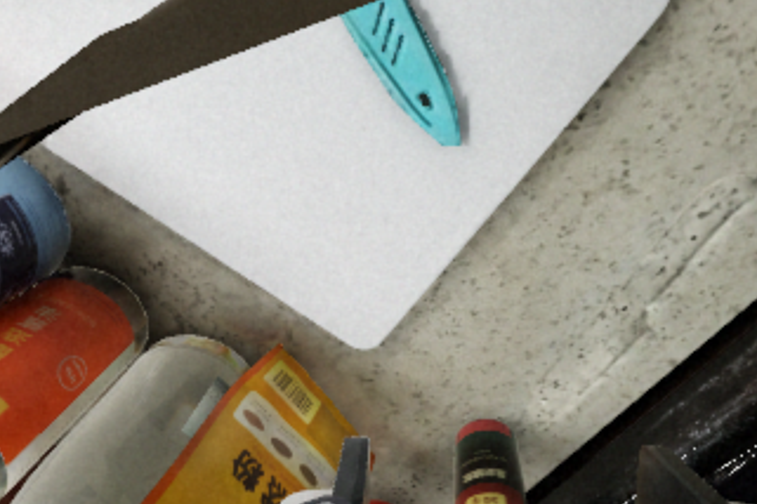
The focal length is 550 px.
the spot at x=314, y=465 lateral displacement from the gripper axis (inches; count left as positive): 3.2
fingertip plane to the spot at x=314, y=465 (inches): 6.1
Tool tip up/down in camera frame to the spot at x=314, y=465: down
